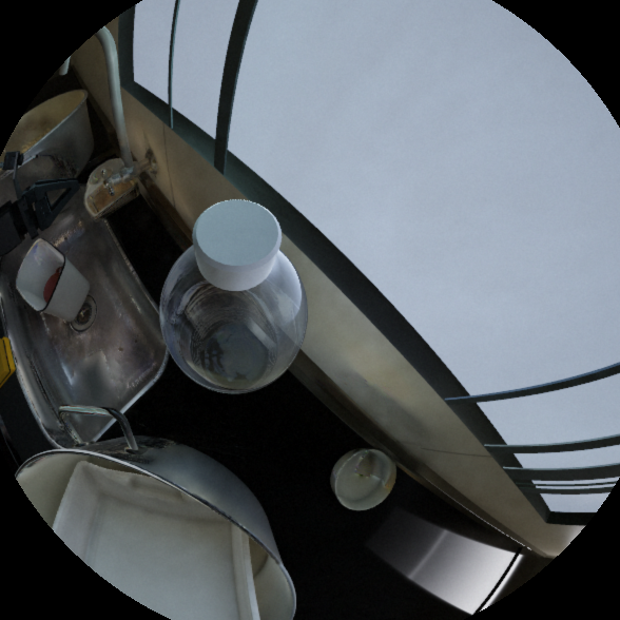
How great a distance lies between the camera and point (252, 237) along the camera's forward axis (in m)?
0.075

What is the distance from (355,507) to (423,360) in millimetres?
313

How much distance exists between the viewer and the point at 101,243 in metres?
0.440

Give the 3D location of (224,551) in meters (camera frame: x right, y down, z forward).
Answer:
(-0.130, 0.359, 0.211)

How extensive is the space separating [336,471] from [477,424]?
234mm

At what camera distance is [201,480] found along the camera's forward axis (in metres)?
0.193

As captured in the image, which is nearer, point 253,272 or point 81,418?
point 253,272

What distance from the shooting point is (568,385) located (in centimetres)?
8.2

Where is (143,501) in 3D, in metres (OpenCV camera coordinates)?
(-0.257, 0.295, 0.223)

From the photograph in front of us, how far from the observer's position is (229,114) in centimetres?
13.6

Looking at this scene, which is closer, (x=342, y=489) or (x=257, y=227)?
(x=257, y=227)

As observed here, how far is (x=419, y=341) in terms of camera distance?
0.655ft

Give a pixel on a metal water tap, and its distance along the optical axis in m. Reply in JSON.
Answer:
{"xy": [142, 167], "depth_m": 0.284}

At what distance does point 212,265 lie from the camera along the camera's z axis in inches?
2.72

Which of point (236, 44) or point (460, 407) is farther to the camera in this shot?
point (460, 407)

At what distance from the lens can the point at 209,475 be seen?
0.727 feet

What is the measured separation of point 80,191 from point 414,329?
0.778 meters

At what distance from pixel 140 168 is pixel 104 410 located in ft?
1.194

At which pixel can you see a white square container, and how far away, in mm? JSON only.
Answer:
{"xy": [70, 283], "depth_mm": 331}
